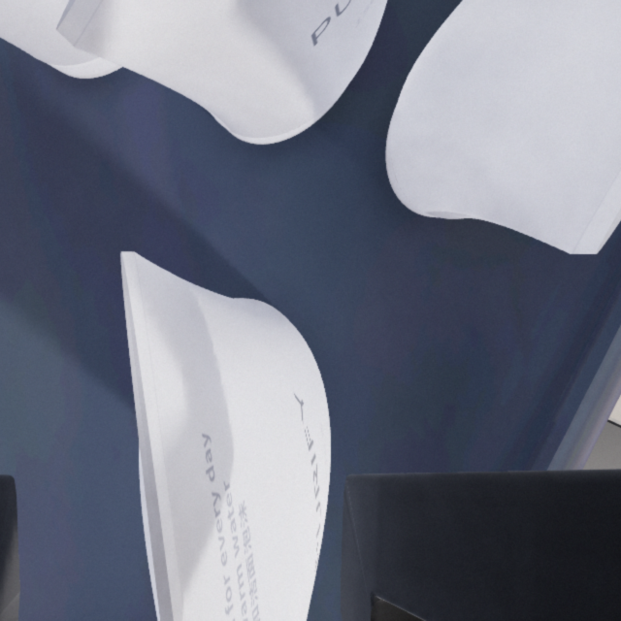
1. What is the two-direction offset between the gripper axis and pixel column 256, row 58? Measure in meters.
Right by 0.010 m, up by 0.050 m
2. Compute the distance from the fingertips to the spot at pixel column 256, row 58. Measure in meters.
0.074 m
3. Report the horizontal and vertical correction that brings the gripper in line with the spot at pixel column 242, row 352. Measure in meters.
Right by 0.008 m, up by 0.011 m
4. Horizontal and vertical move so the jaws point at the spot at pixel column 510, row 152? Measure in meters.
Right by 0.039 m, up by 0.037 m
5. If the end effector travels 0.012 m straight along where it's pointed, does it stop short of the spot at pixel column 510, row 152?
Yes
